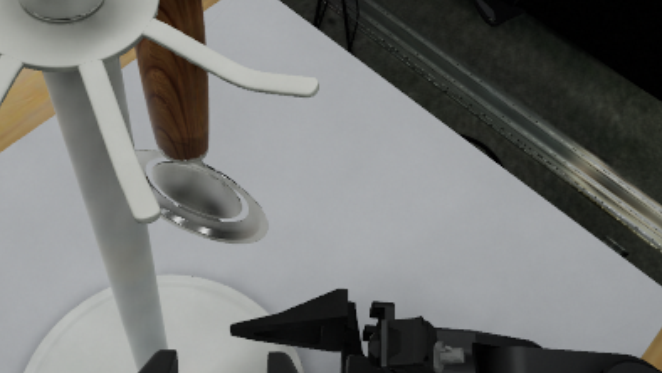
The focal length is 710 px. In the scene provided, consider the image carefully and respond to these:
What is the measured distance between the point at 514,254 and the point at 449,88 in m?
0.887

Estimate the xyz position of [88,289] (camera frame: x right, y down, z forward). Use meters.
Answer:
(-0.189, 0.080, 0.543)

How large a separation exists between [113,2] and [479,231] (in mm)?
504

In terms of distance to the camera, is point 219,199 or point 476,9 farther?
point 476,9

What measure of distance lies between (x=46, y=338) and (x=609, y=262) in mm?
461

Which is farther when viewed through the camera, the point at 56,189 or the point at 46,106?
the point at 46,106

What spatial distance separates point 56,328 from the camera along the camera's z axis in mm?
512

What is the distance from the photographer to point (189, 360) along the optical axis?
0.516 metres

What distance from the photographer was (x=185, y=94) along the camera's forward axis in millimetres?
232

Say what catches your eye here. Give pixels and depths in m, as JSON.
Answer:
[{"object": "round-headed utensil", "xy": [189, 116], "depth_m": 0.243}]

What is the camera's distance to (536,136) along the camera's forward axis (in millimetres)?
1426

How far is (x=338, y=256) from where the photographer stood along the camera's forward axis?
1.930ft

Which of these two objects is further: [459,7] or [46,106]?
[459,7]

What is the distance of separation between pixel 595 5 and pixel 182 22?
145.7 cm

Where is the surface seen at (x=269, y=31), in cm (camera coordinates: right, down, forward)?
(-6.1, -15.2, 70.1)

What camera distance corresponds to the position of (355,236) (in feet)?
1.968

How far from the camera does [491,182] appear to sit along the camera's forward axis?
64.7cm

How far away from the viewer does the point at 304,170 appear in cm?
62.6
